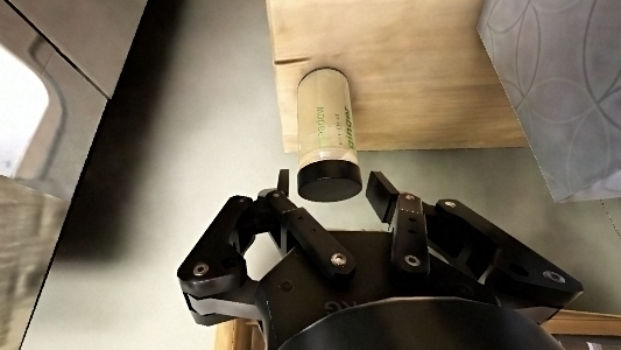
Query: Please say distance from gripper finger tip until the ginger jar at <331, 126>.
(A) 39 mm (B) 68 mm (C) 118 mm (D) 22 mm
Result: A
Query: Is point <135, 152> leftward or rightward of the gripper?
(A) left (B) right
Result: A
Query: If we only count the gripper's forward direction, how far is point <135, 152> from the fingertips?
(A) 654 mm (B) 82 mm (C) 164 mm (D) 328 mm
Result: C
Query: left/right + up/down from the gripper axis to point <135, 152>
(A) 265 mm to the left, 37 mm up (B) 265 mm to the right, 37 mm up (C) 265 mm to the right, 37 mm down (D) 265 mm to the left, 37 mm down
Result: D
